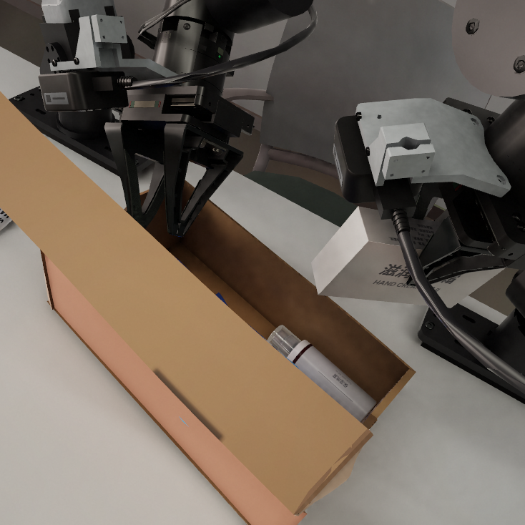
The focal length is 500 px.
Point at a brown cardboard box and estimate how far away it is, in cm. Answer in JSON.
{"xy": [168, 312], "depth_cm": 21.4}
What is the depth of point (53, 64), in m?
0.323
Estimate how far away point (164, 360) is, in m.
0.205
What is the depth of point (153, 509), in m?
0.376
